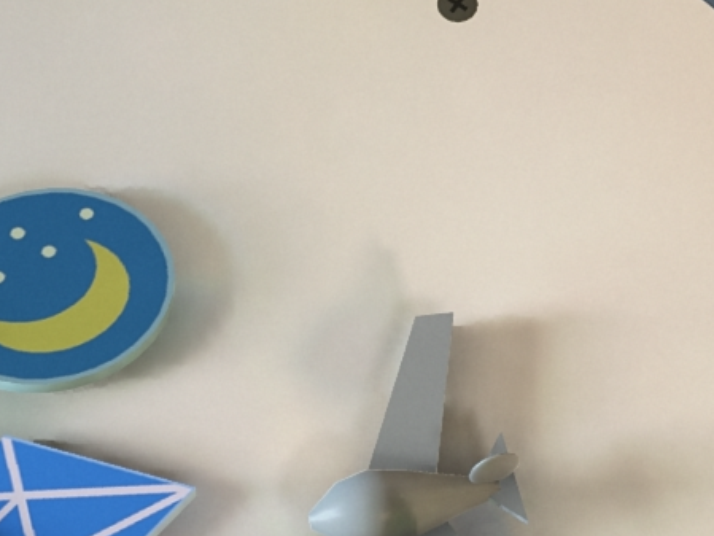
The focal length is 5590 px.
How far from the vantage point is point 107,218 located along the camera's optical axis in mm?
1073

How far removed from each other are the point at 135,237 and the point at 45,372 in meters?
0.03

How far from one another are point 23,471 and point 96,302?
37 millimetres

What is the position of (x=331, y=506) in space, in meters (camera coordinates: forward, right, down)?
(1.038, -0.005, 0.044)

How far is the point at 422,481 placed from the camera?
40.93 inches

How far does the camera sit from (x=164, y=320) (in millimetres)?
1066

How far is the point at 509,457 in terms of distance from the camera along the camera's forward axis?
103.7 centimetres

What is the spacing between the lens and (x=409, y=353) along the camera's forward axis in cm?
105.9

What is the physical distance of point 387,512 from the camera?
1.04 meters

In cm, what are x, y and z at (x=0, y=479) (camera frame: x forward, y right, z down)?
(104.9, -6.7, 4.0)

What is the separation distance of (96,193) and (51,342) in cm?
3.3

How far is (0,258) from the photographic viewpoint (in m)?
1.07

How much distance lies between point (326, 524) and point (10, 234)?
0.09 m

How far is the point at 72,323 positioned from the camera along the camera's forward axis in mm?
1064
